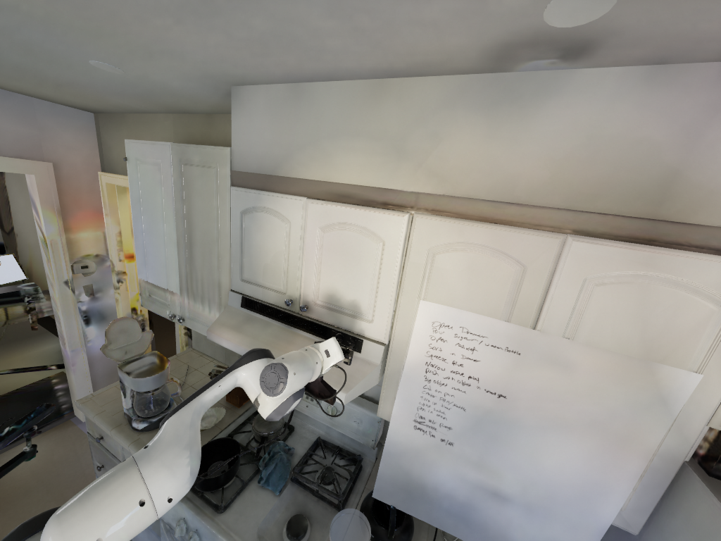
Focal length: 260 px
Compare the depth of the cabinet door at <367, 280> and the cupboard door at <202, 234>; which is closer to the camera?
the cabinet door
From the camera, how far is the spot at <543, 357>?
approximately 27.4 inches
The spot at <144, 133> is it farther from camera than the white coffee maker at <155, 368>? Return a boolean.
true
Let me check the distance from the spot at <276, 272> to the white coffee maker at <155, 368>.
approximately 38.0 inches
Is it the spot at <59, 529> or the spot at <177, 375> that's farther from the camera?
the spot at <177, 375>
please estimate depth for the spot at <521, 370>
approximately 28.5 inches
